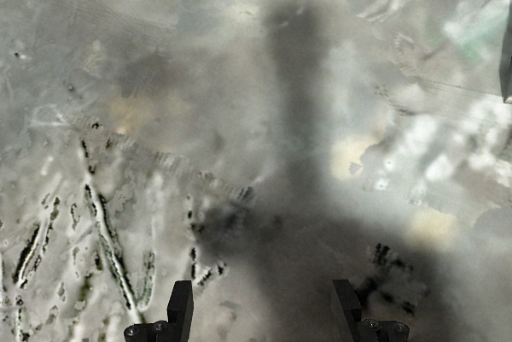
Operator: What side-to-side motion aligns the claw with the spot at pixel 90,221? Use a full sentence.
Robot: In the left-right direction, the spot at pixel 90,221 is displaced from the claw by 11cm to the left.
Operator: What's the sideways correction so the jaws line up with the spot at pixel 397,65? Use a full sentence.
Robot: Lining my fingers up with the spot at pixel 397,65 takes a sideways move of 10cm to the right.
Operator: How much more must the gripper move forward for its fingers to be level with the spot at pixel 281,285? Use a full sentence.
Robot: The gripper's remaining advance to be level with the spot at pixel 281,285 is 6cm.
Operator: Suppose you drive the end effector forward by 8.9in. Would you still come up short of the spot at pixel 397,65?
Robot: No.
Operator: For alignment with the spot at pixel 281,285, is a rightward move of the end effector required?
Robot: Yes.
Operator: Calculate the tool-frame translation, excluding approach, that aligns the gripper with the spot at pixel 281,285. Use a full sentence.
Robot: The in-plane displacement from the gripper axis to the spot at pixel 281,285 amounts to 2cm to the right and 4cm down.
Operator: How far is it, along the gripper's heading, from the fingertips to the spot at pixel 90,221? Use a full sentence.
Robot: Counting only the direction the gripper points, the spot at pixel 90,221 is ahead of the jaw tips by 10cm.
